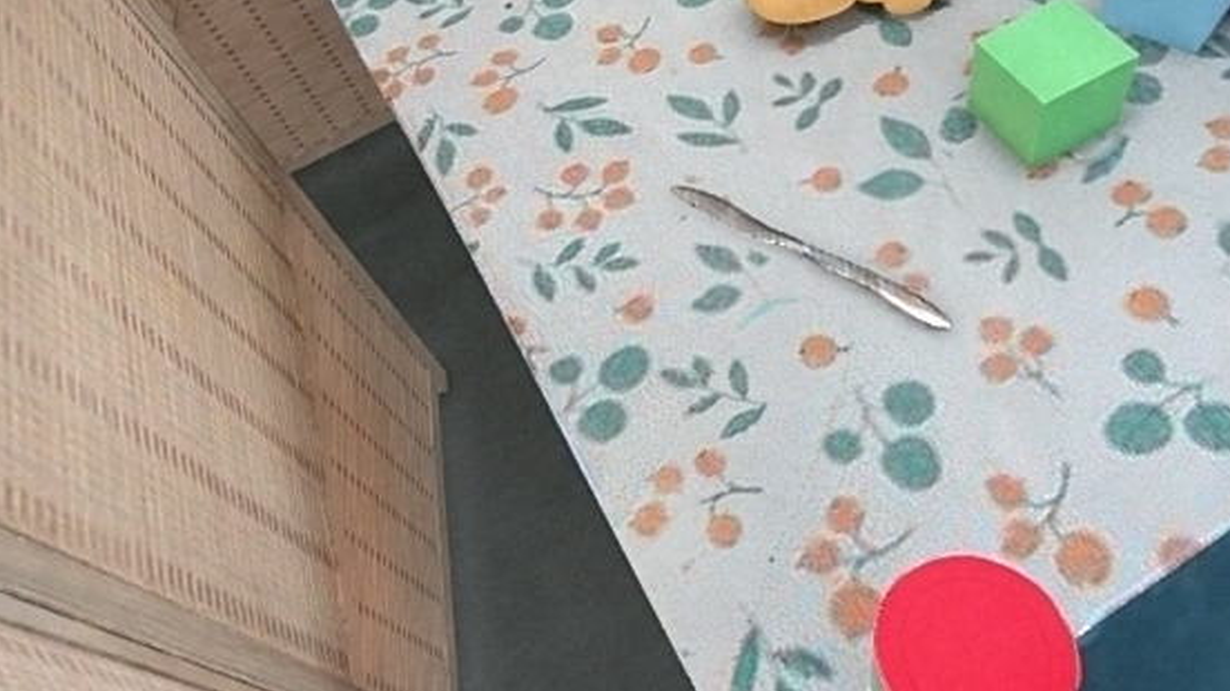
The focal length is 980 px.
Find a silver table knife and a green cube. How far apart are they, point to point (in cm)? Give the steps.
Silver table knife: pixel (896, 293), depth ≈ 64.1 cm
Green cube: pixel (1052, 72), depth ≈ 63.2 cm
Offset in the image plane ≈ 17.4 cm
Depth offset = 64.1 − 63.2 = 0.9 cm
Total distance = √(offset in the image plane² + depth offset²) = √(17.4² + 0.9²) = 17.4 cm
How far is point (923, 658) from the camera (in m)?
0.342
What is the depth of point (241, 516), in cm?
83.5
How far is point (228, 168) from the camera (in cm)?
98.7
